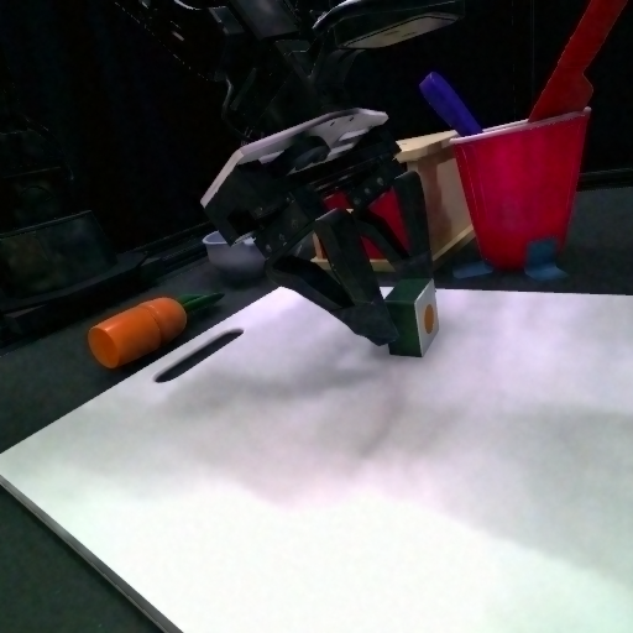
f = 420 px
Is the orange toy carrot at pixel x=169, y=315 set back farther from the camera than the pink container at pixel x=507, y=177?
Yes.

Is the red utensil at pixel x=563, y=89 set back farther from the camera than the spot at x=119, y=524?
Yes.

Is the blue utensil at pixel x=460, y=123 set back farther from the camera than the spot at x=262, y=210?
Yes.

